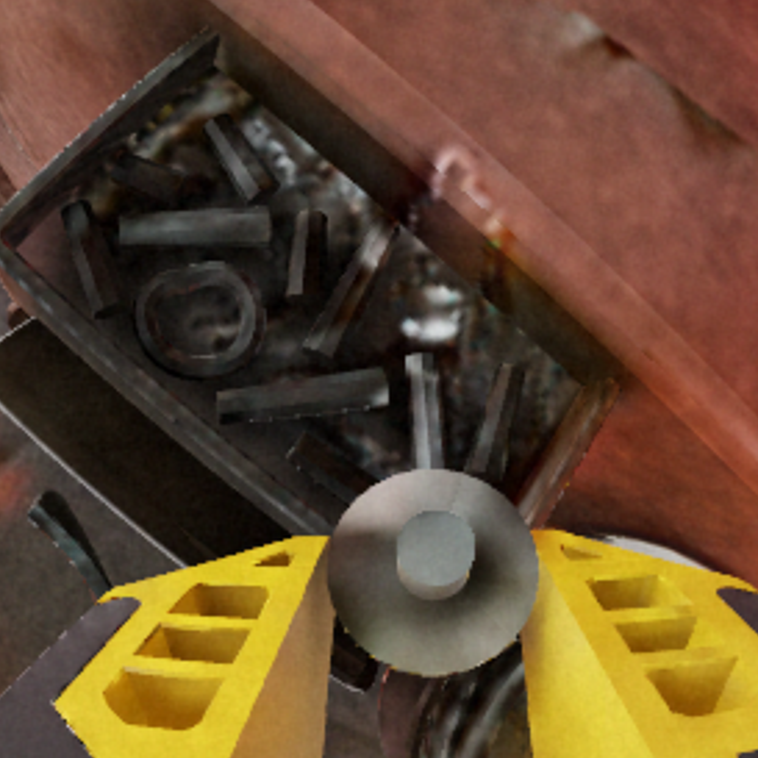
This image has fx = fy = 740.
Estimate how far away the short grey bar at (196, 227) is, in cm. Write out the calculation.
Actual size ~ 3.6 cm
Endpoints: (119, 230), (271, 226)
Size in pixels = sqrt((271 - 119)**2 + (230 - 226)**2) = 152 px
Depth = focal length * actual size / size in pixels = 740 * 3.6 / 152 = 17.5 cm
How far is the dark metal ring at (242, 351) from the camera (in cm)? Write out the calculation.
Actual size ~ 3.1 cm
Endpoints: (136, 341), (263, 306)
Size in pixels = sqrt((263 - 136)**2 + (341 - 306)**2) = 132 px
Depth = focal length * actual size / size in pixels = 740 * 3.1 / 132 = 17.4 cm
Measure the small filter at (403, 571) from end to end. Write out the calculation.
Actual size ~ 2.9 cm
Endpoints: (328, 571), (538, 571)
Size in pixels = 538 - 328 = 210 px
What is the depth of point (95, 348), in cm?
14.6
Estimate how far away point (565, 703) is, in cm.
8.1
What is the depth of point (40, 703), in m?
0.06
